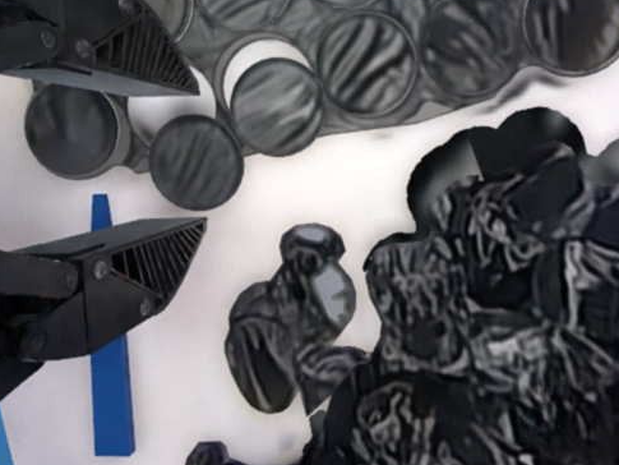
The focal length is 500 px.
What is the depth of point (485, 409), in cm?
19.0
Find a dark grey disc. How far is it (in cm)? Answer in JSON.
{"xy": [199, 167], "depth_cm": 20.2}
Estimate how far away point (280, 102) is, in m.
0.198
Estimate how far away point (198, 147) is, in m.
0.200
